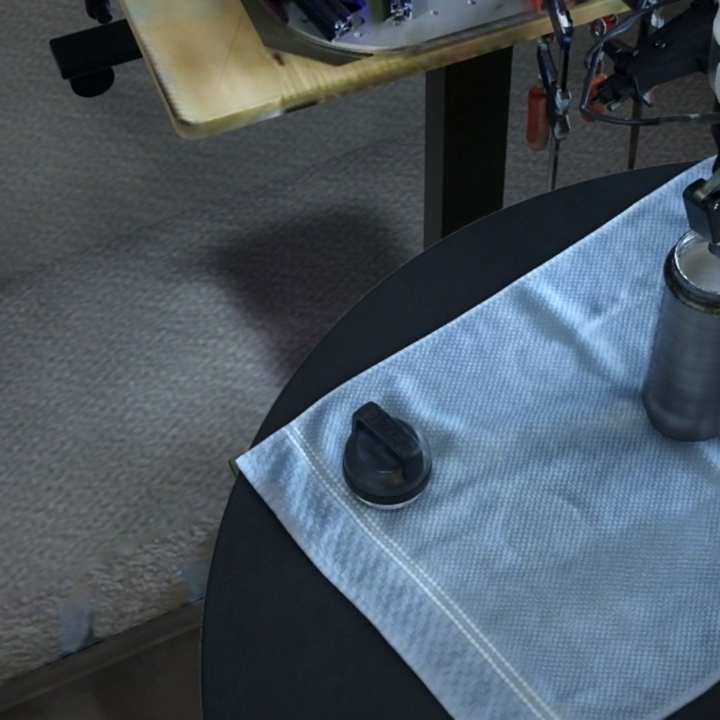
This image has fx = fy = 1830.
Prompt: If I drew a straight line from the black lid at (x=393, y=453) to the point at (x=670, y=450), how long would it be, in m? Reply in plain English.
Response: The distance is about 0.25 metres.

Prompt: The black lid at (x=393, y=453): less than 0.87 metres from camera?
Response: No.

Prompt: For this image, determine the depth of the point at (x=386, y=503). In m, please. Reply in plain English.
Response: Roughly 1.57 metres from the viewpoint.

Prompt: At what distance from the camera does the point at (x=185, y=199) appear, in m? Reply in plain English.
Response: I'd say 2.81 metres.

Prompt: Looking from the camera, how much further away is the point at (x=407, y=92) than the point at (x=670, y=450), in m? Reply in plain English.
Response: Looks like 1.31 metres.

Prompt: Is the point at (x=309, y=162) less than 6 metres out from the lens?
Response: Yes.

